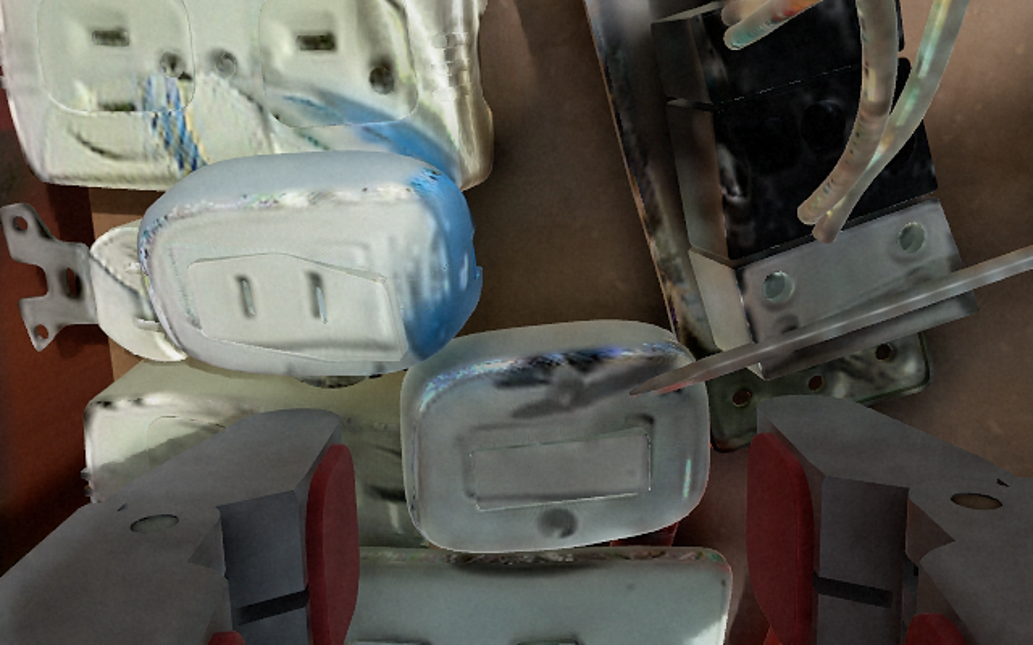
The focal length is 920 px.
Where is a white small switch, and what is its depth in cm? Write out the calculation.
Position in the image: (515, 445)
Endpoints: (402, 448), (709, 423)
Apparent size = √((709 - 402)² + (448 - 423)²) = 308 px
Real size ≈ 5.8 cm
Depth = focal length · real size / apparent size = 920 · 5.8 / 308 = 17.3 cm
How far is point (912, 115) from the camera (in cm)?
10.0
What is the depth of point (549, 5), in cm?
18.8
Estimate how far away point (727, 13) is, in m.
0.12
